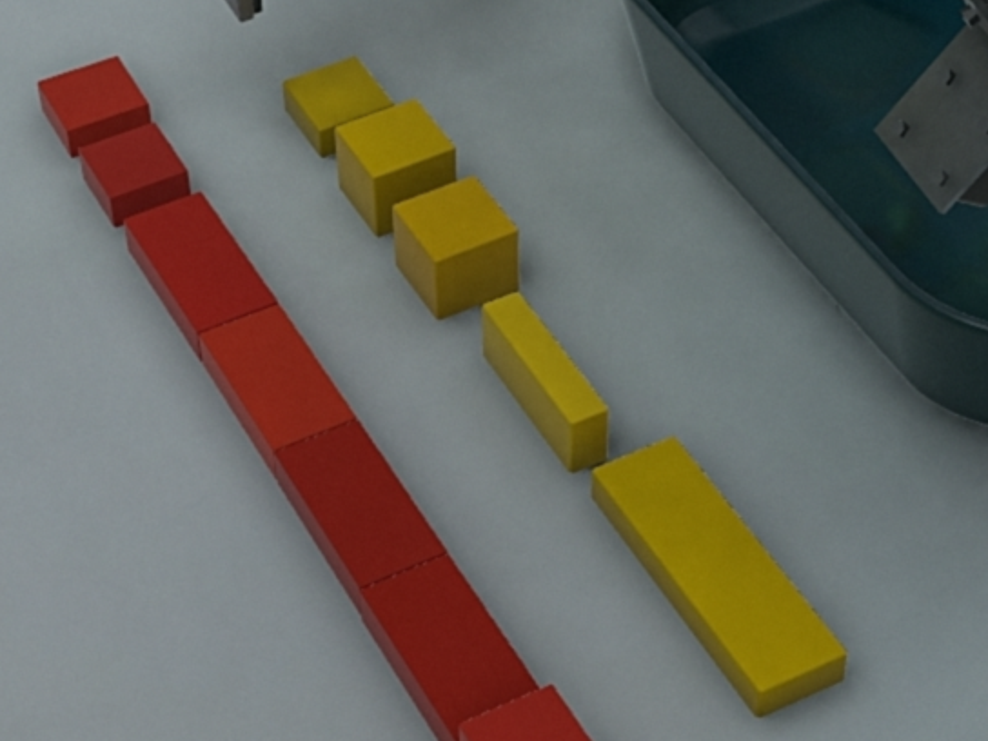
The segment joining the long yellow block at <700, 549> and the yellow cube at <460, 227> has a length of 5.3 inches.
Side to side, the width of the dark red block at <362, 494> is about 1.2 inches.
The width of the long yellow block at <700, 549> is 1.2 inches.
